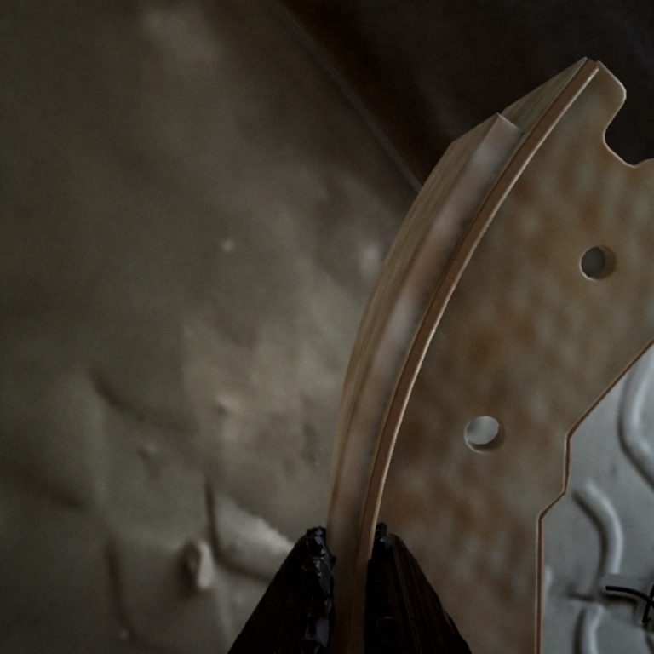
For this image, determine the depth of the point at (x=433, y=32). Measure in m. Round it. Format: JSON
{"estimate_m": 0.14}
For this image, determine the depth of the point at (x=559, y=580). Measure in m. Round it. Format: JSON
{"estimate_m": 0.17}
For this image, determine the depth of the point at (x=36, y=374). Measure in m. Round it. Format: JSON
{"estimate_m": 0.14}
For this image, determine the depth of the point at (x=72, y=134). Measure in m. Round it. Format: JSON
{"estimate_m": 0.14}
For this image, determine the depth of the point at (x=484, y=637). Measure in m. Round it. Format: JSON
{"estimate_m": 0.11}
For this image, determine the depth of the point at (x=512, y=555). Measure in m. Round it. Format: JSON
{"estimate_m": 0.10}
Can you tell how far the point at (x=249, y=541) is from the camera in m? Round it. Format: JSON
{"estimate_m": 0.15}
